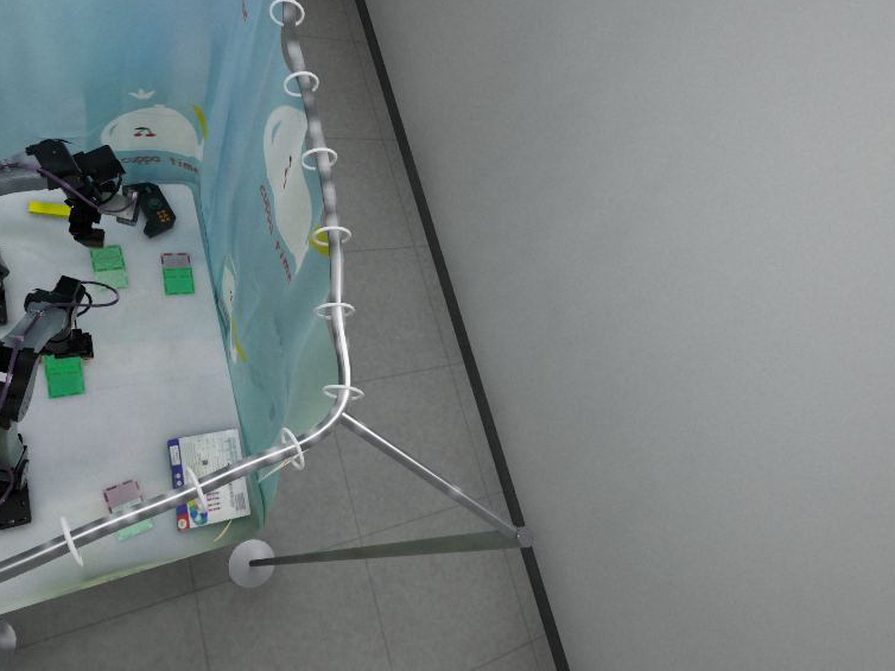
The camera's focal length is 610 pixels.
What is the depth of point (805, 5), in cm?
137.5
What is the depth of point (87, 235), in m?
1.33
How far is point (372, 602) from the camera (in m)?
2.29
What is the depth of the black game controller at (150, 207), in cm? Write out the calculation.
True size ≈ 15.0 cm
Opposite edges: (137, 184), (163, 231)
Size in the image = sqrt((163 - 137)^2 + (231 - 184)^2) = 54 px
Distance from the camera = focal length * true size / size in the image = 610 * 15.0 / 54 = 169.4 cm
